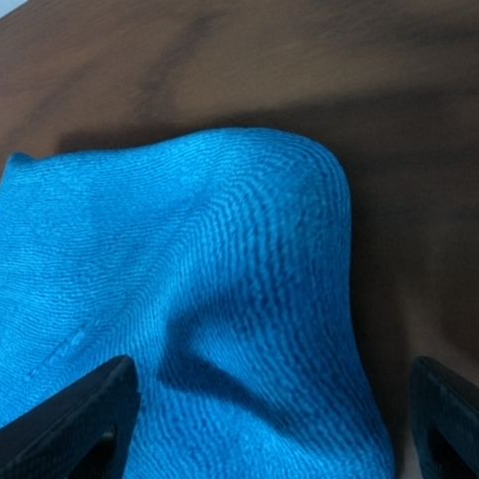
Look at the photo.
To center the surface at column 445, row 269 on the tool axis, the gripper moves 4.9 centimeters right and 1.3 centimeters up.
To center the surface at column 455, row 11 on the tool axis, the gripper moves 5.3 centimeters right and 8.0 centimeters up.
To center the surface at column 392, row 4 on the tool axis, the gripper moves 3.8 centimeters right and 8.3 centimeters up.
